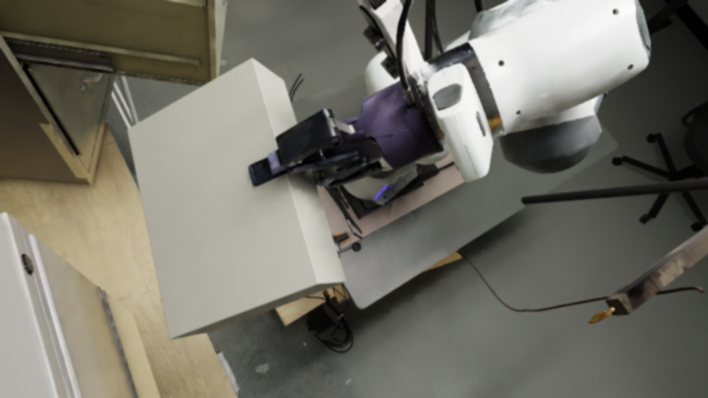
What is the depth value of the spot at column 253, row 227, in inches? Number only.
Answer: 17
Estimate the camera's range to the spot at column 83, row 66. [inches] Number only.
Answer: 29
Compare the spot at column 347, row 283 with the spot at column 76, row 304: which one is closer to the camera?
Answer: spot at column 76, row 304
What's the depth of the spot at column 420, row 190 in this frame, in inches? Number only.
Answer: 52
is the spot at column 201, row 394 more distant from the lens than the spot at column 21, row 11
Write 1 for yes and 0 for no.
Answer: 1
